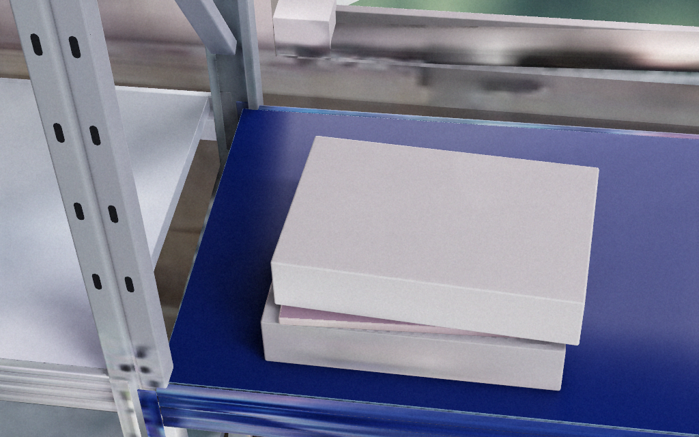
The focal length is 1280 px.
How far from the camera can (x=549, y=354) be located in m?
1.03

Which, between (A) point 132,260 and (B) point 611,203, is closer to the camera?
(A) point 132,260

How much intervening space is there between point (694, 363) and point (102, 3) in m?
0.84

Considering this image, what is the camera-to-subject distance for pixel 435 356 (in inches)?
41.54

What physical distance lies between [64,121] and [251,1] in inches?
16.66

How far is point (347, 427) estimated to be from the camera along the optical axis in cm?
107.4

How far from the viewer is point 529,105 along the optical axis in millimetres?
1555

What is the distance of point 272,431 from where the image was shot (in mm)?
1094

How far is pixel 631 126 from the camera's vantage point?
5.098 ft

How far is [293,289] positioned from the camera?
1.04 metres

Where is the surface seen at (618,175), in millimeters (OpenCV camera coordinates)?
(262, -42, 1253)

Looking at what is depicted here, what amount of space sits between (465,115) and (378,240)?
1.869 ft

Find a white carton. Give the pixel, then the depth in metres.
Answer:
(373, 233), 1.049 metres

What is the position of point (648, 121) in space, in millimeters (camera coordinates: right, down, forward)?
(359, -116, 1545)

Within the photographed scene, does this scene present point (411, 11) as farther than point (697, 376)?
Yes

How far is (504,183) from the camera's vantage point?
1.09 meters

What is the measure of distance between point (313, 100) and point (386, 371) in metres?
0.59

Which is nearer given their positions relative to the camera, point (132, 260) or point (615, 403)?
point (132, 260)
